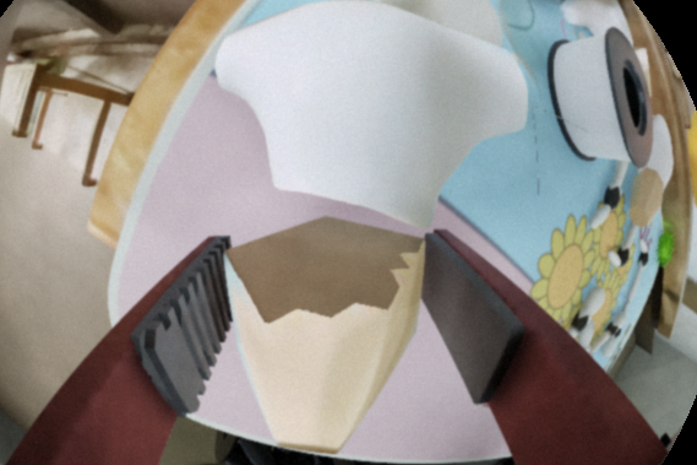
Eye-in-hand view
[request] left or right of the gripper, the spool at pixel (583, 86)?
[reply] right
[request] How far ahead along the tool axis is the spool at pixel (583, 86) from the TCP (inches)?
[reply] 1.7 in
